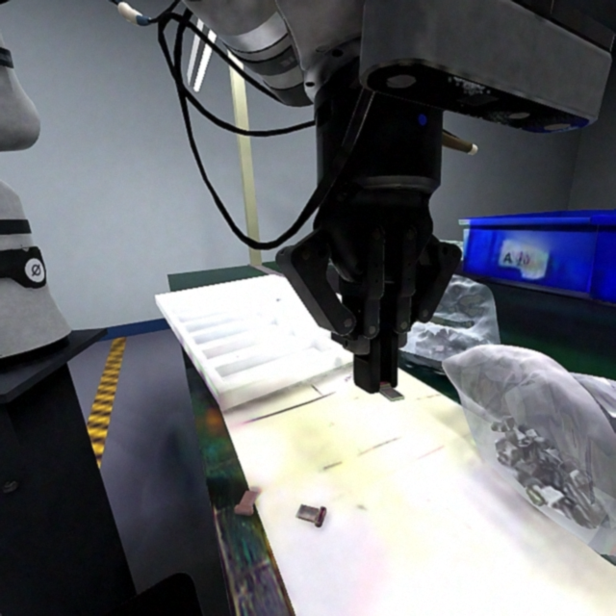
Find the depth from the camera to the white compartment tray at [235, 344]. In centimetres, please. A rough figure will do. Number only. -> 48
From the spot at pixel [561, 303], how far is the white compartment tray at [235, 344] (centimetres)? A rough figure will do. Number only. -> 66
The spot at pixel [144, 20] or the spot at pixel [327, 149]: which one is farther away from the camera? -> spot at pixel [144, 20]
